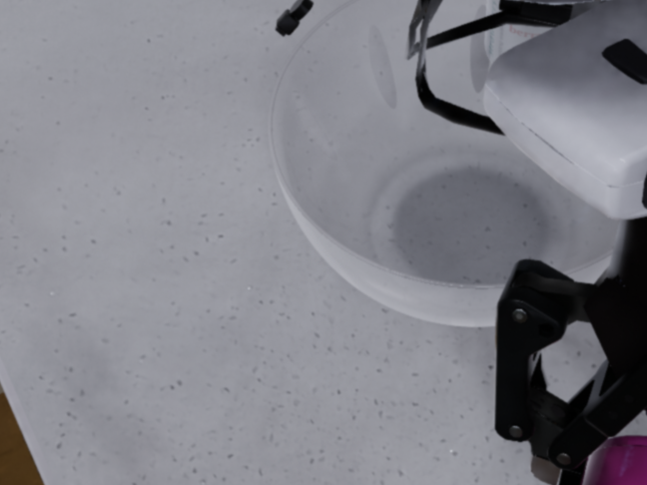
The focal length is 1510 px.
In this image, the depth of the spot at pixel column 396, row 357 is roughly 74.4 cm.
Of the pair the spot at pixel column 553, row 124 and the spot at pixel column 359, row 368, the one farther out is the spot at pixel column 359, row 368.
Of the two, the spot at pixel column 571, row 294 and the spot at pixel column 59, row 205, the farther is the spot at pixel column 59, row 205.
The vector from the spot at pixel column 59, row 205 to the spot at pixel column 396, row 357 has a length of 20.5 cm.
The spot at pixel column 204, row 102 is at a depth of 84.9 cm.
Going straight from the spot at pixel column 100, row 47 to the spot at pixel column 204, row 102 covers 7.7 cm.
